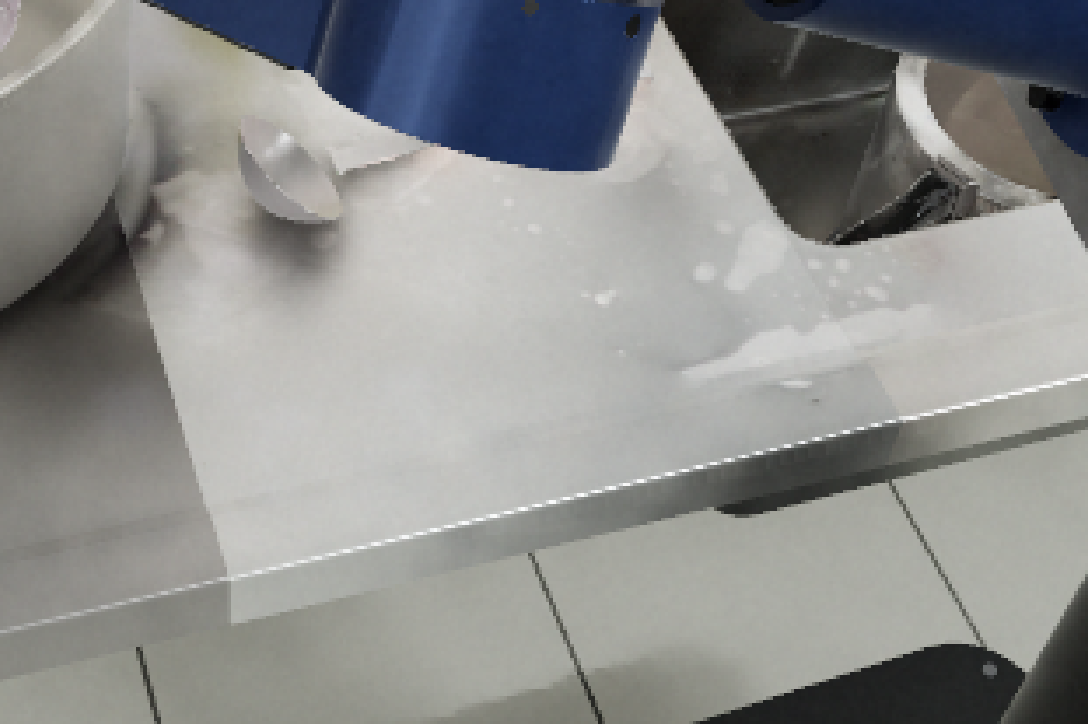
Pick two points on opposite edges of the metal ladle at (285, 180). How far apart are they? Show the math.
Actual span ≈ 7.5 cm
Edges: (238, 133), (324, 219)
Span in pixels = √((324 - 238)² + (219 - 133)²) = 122 px
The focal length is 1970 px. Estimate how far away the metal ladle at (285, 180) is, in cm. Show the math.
Depth = focal length × actual span / span in pixels = 1970 × 7.5 / 122 = 121.1 cm
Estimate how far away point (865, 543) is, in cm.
216.7
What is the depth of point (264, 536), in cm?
103.9
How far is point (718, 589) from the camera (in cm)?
211.1
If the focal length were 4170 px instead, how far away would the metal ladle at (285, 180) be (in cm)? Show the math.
Depth = focal length × actual span / span in pixels = 4170 × 7.5 / 122 = 256.4 cm
